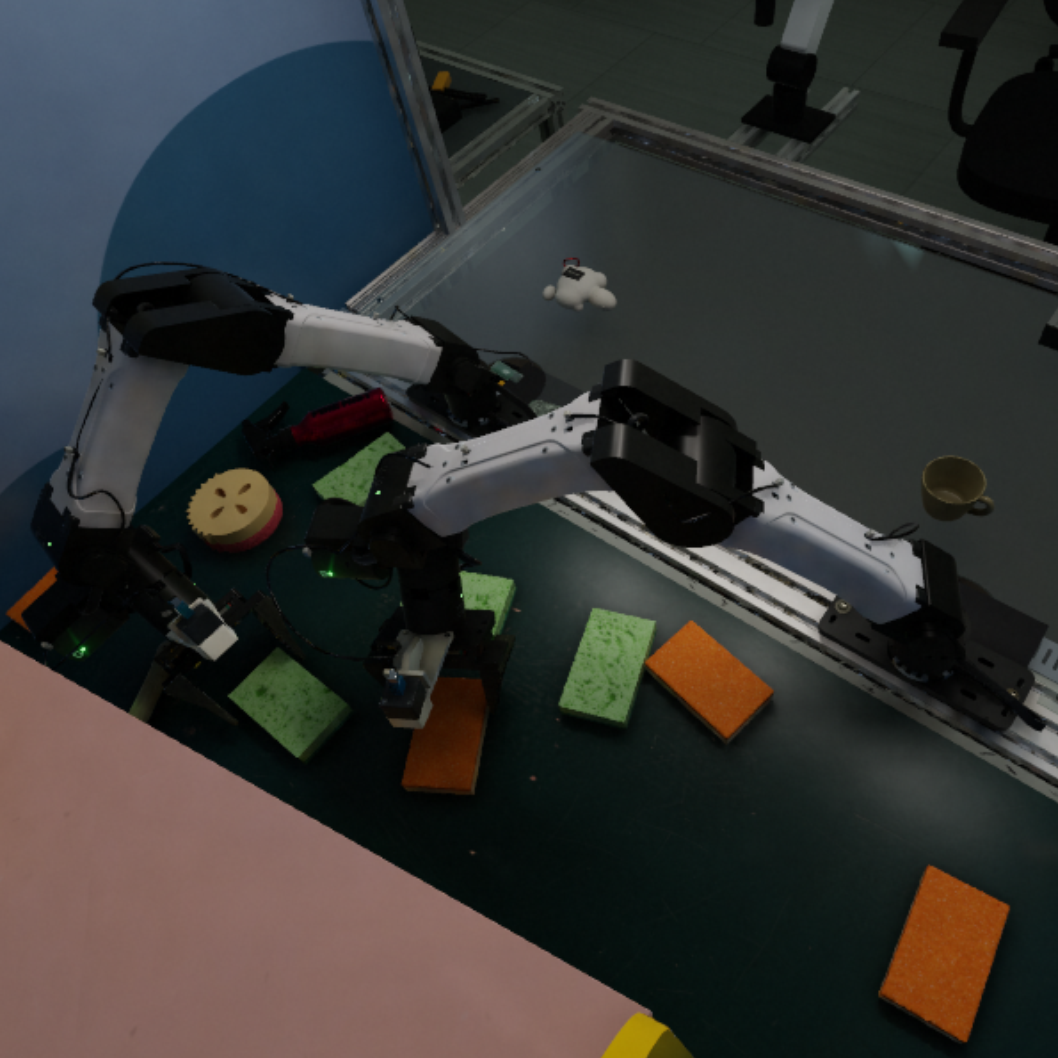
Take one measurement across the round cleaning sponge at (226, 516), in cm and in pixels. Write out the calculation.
Real size ≈ 10.0 cm
Opposite edges: (199, 537), (270, 484)
Size in the image = √((270 - 199)² + (537 - 484)²) = 89 px
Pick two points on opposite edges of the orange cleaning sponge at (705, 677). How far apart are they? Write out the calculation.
Real size ≈ 11.5 cm
Opposite edges: (667, 642), (751, 719)
Size in the image = √((751 - 667)² + (719 - 642)²) = 114 px
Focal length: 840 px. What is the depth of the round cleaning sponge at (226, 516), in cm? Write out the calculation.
Depth = focal length · real size / size in the image = 840 · 10.0 / 89 = 94.4 cm
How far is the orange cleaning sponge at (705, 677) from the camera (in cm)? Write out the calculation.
Depth = focal length · real size / size in the image = 840 · 11.5 / 114 = 84.7 cm
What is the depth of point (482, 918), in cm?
36.4
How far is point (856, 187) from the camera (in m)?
1.26
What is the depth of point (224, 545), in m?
0.99
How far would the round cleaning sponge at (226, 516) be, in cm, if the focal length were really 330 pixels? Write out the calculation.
Depth = focal length · real size / size in the image = 330 · 10.0 / 89 = 37.1 cm
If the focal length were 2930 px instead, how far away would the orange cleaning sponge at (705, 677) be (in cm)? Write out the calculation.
Depth = focal length · real size / size in the image = 2930 · 11.5 / 114 = 295.6 cm
